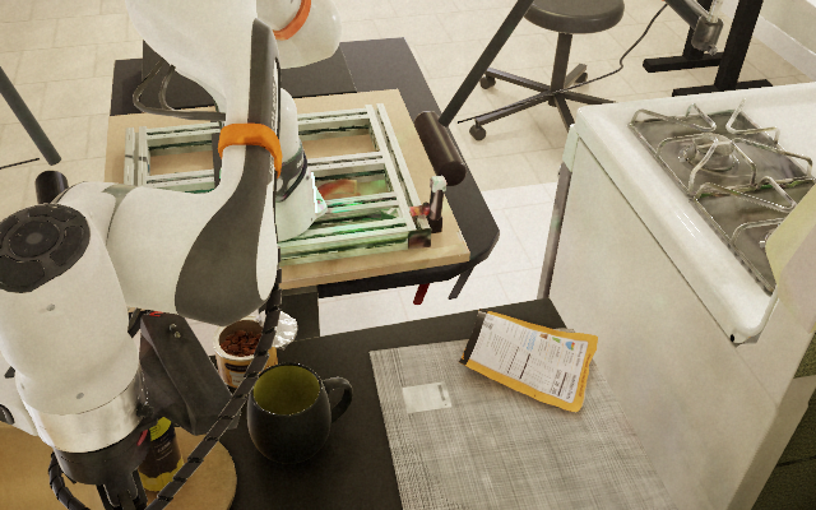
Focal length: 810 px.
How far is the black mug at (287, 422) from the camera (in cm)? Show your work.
True size ≈ 11.9 cm
Edges: (269, 458), (313, 371)
Size in pixels = √((313 - 269)² + (458 - 371)²) = 97 px
Depth = focal length × true size / size in pixels = 810 × 11.9 / 97 = 99.4 cm
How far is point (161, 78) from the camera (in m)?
1.878
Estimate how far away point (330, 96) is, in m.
1.765
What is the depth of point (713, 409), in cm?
109.2
